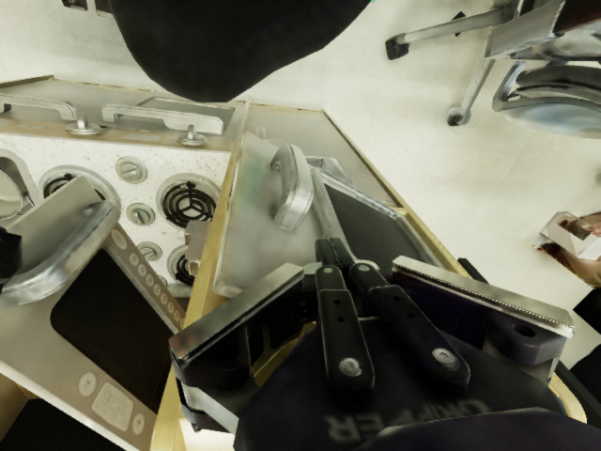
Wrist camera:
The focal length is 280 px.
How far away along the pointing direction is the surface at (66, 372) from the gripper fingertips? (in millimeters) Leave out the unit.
14
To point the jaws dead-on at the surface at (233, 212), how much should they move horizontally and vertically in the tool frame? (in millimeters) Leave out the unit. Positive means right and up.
-58, 23
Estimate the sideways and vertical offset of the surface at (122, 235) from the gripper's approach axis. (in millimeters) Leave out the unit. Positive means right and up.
-197, -40
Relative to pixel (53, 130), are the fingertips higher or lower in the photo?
lower
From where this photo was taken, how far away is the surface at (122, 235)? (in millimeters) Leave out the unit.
303
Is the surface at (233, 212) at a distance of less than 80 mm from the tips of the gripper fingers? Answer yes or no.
yes
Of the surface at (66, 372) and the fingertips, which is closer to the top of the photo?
the fingertips
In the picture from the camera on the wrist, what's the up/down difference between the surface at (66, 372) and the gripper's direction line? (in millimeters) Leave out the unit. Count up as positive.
-96
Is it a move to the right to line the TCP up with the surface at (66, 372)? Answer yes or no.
no
